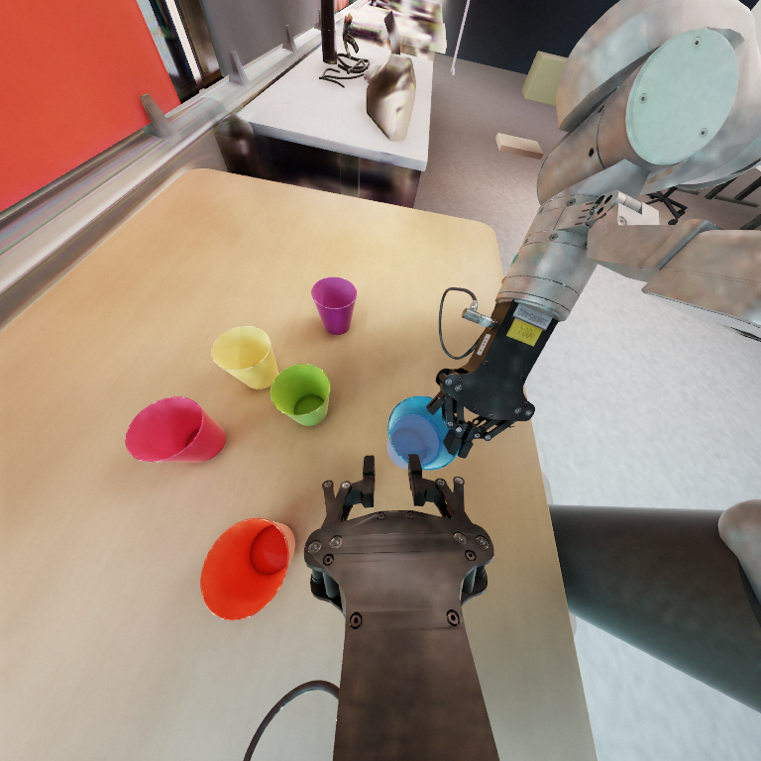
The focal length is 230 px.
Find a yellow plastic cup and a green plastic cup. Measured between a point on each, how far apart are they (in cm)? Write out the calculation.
Yellow plastic cup: at (245, 353), depth ≈ 36.4 cm
Green plastic cup: at (312, 391), depth ≈ 36.9 cm
Difference across the image ≈ 12.3 cm
Depth difference = 36.9 - 36.4 = 0.5 cm
Distance = sqrt(difference across the image^2 + depth difference^2) = sqrt(12.3^2 + 0.5^2) = 12.3 cm
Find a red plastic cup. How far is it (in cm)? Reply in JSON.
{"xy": [251, 556], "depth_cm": 27.4}
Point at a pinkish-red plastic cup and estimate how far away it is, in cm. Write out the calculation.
Pixel: (145, 437)
Edge pixels: (175, 396), (175, 461)
Apparent span = 461 - 396 = 65 px
Real span ≈ 7.6 cm
Depth = focal length * real span / apparent span = 230 * 7.6 / 65 = 26.9 cm
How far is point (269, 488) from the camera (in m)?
0.311
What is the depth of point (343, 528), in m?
0.117
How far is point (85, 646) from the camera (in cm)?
23.0
